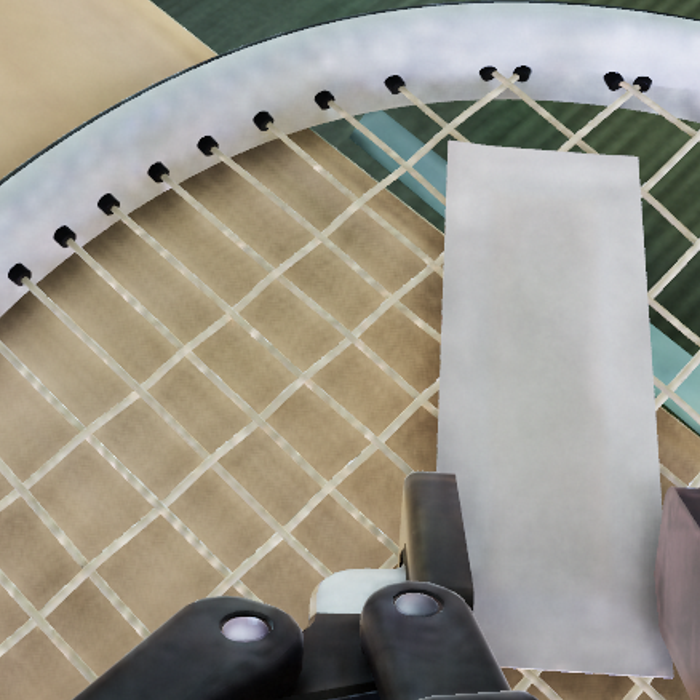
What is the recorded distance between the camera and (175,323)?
8.16 inches

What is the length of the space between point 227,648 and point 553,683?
0.274ft

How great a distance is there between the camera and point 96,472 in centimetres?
19.4

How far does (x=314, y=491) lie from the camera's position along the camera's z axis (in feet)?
0.634

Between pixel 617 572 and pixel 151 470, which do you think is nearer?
pixel 617 572

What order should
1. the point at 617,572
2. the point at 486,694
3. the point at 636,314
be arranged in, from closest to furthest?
the point at 486,694 < the point at 617,572 < the point at 636,314

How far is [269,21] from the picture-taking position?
1249 mm

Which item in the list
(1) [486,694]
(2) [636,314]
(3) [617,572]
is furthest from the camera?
(2) [636,314]

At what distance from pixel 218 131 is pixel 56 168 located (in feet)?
0.106

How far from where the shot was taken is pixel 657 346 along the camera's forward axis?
3.534ft

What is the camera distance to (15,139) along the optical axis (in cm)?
22.5

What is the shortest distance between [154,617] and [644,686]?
7.7 centimetres

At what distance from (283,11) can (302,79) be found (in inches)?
43.21

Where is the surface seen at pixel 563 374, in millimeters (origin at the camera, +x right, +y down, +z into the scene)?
(35, 4, 186)

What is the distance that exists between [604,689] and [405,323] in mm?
72

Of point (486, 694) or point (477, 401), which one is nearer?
point (486, 694)

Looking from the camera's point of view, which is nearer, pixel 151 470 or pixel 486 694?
pixel 486 694

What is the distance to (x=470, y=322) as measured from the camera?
19.1 cm

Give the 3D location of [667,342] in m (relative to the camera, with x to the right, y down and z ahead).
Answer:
(0.306, -0.007, 1.079)

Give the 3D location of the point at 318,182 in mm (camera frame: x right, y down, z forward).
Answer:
(-6, -33, 223)

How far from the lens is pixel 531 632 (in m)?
0.167

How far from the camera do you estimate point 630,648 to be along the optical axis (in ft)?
0.544

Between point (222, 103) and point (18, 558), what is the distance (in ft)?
0.284
